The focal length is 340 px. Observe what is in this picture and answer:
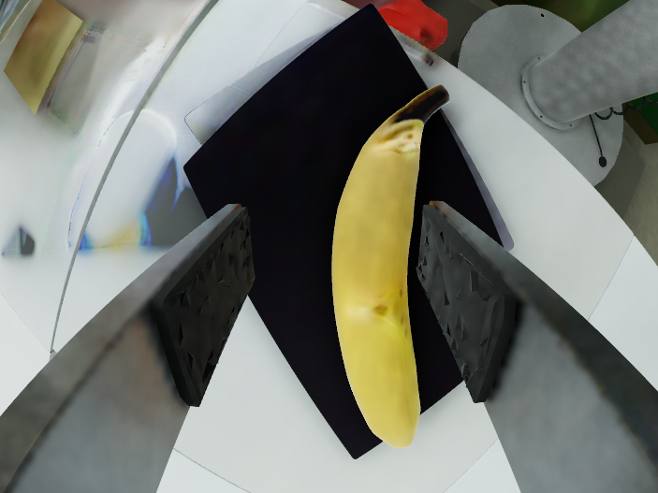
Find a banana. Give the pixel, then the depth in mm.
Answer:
(381, 324), 129 mm

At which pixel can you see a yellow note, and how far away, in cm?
(50,25), 16.2 cm

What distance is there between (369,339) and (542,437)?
0.330ft

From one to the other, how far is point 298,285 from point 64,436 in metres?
0.140

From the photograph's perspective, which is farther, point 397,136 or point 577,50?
point 577,50

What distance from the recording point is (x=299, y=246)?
16.0 centimetres

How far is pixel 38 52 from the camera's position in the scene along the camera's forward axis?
6.47 inches

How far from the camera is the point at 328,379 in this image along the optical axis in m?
0.167

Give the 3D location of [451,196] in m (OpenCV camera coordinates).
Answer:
(0.058, -0.024, 0.154)

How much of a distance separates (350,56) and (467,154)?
0.077 metres

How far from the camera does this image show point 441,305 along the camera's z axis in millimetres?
73

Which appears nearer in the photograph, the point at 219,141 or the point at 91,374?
the point at 91,374

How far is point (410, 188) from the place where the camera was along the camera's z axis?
130mm

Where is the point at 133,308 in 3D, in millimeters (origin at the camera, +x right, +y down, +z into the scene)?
(-27, 8, 41)

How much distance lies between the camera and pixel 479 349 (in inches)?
1.98

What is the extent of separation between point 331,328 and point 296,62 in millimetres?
133

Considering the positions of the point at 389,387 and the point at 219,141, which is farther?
the point at 219,141

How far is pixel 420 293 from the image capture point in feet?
0.524

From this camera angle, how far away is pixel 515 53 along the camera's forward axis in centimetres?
63.6
